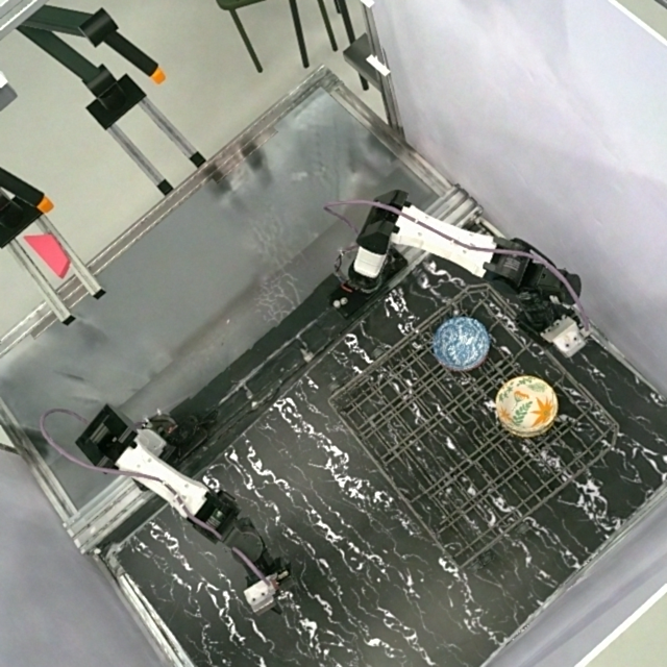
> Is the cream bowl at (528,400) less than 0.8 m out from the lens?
Nope
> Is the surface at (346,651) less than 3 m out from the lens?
Yep
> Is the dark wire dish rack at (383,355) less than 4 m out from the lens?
Yep
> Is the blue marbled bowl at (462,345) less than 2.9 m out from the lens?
Yep
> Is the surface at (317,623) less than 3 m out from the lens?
Yep
